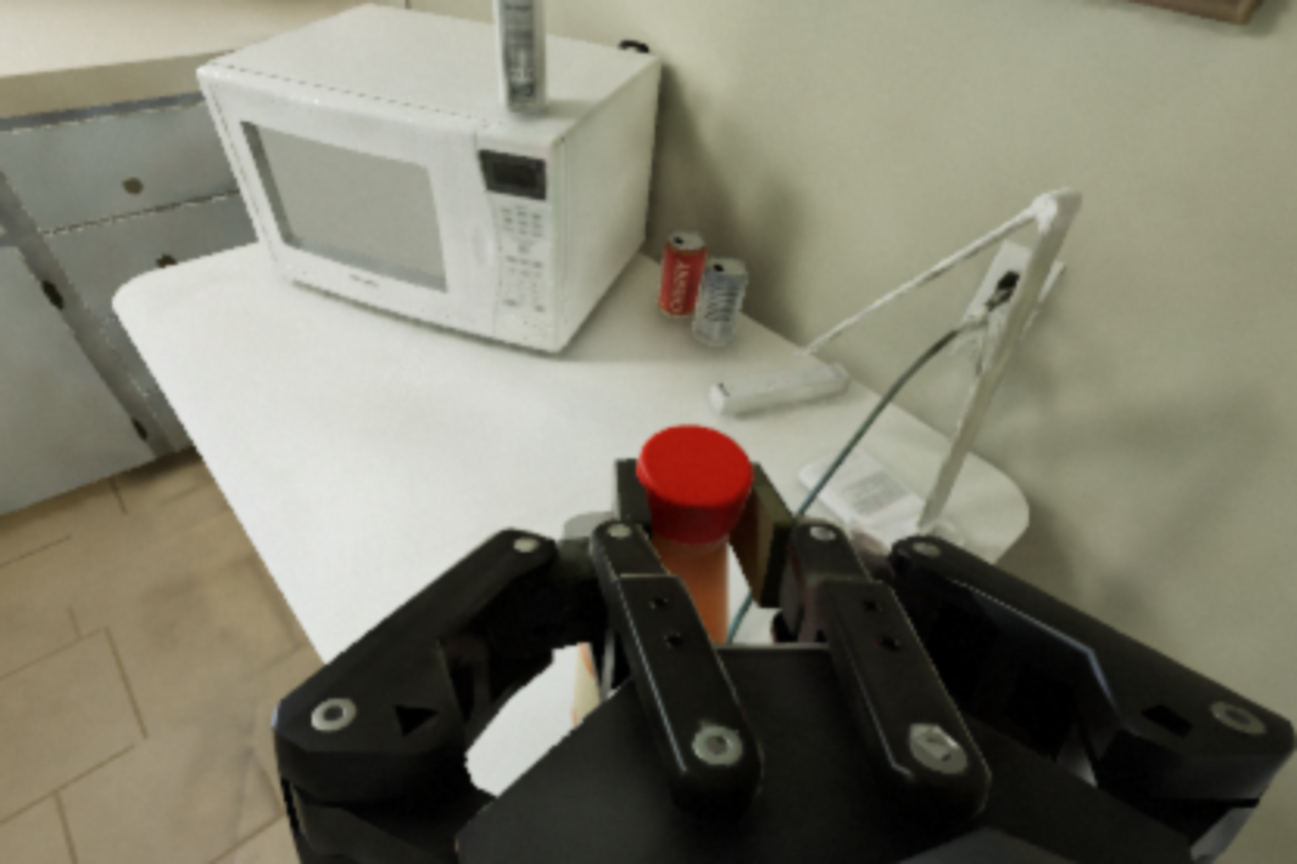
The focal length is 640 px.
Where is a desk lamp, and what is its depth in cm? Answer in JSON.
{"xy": [887, 503], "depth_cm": 77.2}
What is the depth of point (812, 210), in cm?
88.8
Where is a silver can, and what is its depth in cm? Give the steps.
Pixel: (718, 307)
Edge pixels: (711, 345), (729, 256)
Size in the image = √((729 − 711)² + (345 − 256)²) = 91 px
Real size ≈ 13.0 cm
Depth = focal length × real size ÷ size in the image = 640 × 13.0 ÷ 91 = 91.4 cm
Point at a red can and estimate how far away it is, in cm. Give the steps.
Pixel: (687, 244)
Edge pixels: (672, 314), (689, 231)
Size in the image = √((689 − 672)² + (314 − 231)²) = 85 px
Real size ≈ 12.5 cm
Depth = focal length × real size ÷ size in the image = 640 × 12.5 ÷ 85 = 94.1 cm
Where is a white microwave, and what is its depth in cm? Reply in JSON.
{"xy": [394, 129], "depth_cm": 76.8}
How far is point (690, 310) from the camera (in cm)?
103.1
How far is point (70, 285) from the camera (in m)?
1.317
